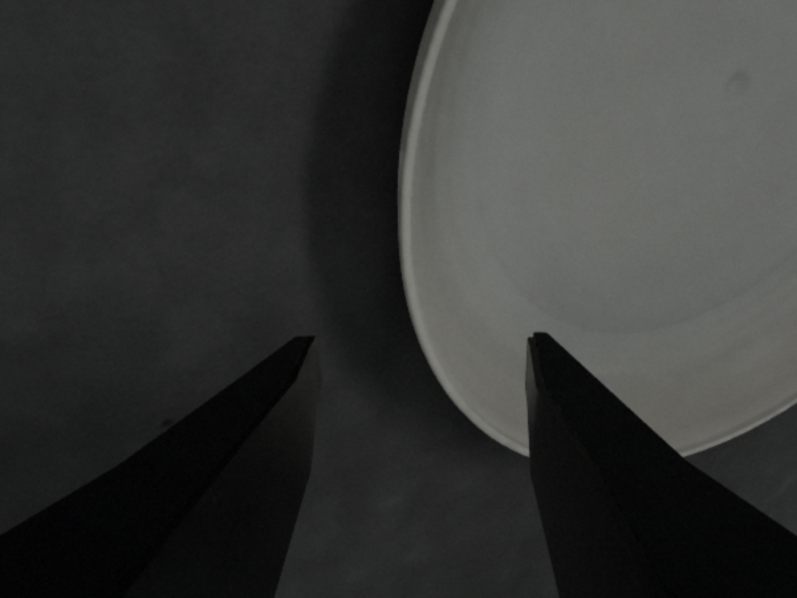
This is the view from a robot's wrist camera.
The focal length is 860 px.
Q1. How far left/right must the TCP travel to sit in line with the spot at pixel (748, 312)?
A1. Right by 9.1 cm.

Q2. What advance is still needed to bring the fingertips level with the spot at pixel (736, 143)?
A2. 10.2 cm.

Q3. The spot at pixel (736, 143), relative to the gripper: left side or right side?
A3. Right.

Q4. how far forward must the claw go to be level with the spot at pixel (748, 312)
A4. 10.8 cm.

